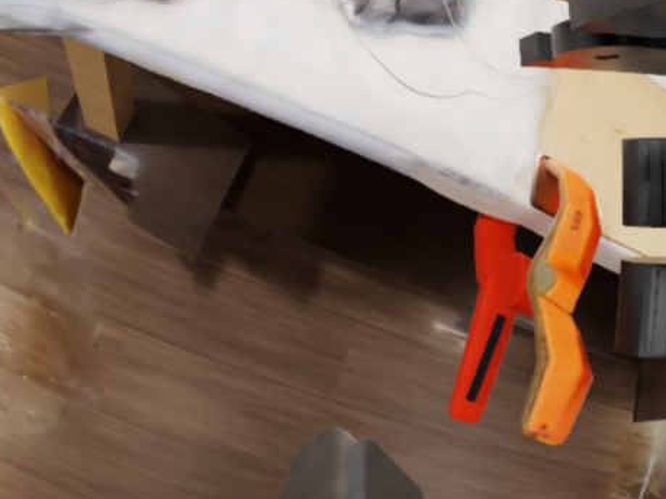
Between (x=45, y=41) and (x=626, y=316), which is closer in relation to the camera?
(x=626, y=316)

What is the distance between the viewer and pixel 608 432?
4.628ft

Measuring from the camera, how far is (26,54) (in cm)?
122.3

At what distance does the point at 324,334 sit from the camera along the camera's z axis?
127.3 centimetres

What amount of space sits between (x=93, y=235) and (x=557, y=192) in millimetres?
1088

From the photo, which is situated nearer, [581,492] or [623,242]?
[623,242]

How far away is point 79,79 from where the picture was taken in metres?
0.70

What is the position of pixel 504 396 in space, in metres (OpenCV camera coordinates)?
(0.422, 0.371, 1.353)

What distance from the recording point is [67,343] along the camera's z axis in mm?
1118

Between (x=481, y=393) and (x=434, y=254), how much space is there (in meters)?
0.71

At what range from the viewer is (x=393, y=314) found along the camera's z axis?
1.33 meters

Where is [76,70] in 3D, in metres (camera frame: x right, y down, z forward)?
(-0.343, -0.232, 0.681)

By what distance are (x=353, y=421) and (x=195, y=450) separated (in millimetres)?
353

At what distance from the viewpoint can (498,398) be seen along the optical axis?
134.8 cm

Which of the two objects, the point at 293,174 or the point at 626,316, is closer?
the point at 626,316

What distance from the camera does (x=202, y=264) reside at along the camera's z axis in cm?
123.6

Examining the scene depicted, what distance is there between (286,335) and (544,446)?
0.72m
